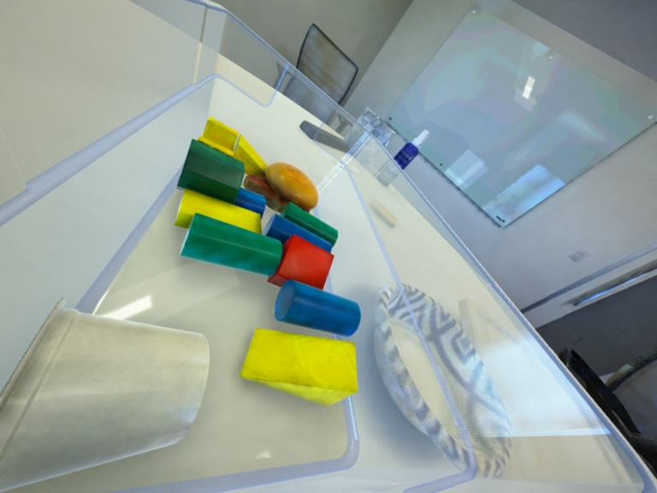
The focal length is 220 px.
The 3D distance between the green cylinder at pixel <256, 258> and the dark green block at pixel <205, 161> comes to 8.3 centimetres.
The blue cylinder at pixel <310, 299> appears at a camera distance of 14.9 centimetres.
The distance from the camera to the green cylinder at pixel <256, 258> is 15.2 centimetres.
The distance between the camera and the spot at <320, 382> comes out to 12.4 centimetres.
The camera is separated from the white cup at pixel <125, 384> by 6.4 centimetres.
